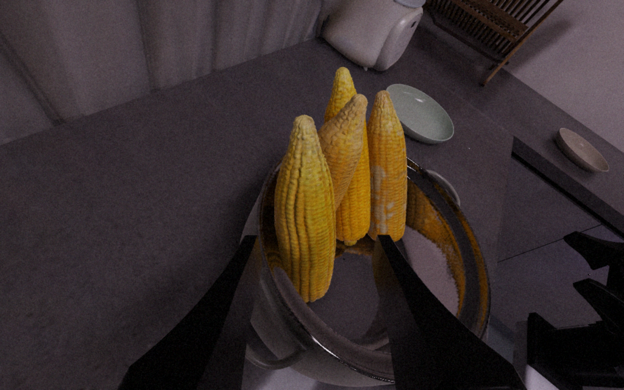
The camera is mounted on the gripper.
Which way, and how far, should the hand shift sideways to be centered on the yellow corn @ column 314, row 245?

0.1 centimetres to the left.

so is point column 282, row 145 left of the tool tip or what
a: Yes
b: No

a

Is 20 centimetres more than the distance from the fingertips to point column 25, row 72?
a: Yes
b: No

b

Do I correct left or right to get aligned with point column 120, row 234?
a: left
b: right

a

Robot, how far forward along the gripper's pointing direction is the yellow corn @ column 314, row 245 from your fingertips?
a: 8.3 centimetres
b: 4.5 centimetres

b

